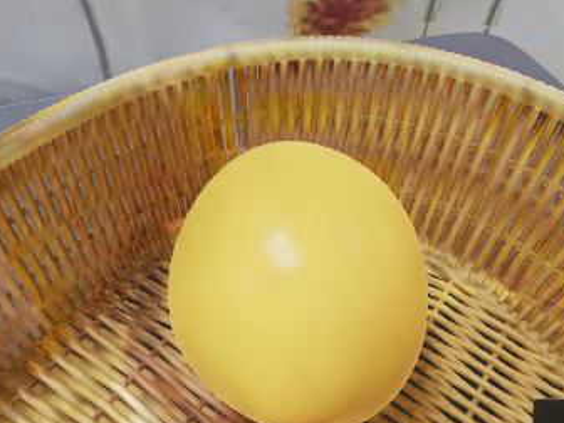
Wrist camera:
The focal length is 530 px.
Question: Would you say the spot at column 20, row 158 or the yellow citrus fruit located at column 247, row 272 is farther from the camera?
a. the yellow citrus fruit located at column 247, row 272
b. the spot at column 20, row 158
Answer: b. the spot at column 20, row 158

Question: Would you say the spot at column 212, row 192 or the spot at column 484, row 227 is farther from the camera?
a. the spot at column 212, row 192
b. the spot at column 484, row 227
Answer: b. the spot at column 484, row 227

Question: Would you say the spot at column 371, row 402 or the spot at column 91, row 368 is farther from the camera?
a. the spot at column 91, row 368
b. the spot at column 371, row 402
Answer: a. the spot at column 91, row 368

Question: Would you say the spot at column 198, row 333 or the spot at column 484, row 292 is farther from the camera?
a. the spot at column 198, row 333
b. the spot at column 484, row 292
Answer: b. the spot at column 484, row 292

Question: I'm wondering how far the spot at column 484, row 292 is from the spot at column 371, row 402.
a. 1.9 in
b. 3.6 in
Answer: b. 3.6 in

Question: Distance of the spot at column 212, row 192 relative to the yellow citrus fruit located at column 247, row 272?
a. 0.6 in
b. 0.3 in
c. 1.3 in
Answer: c. 1.3 in

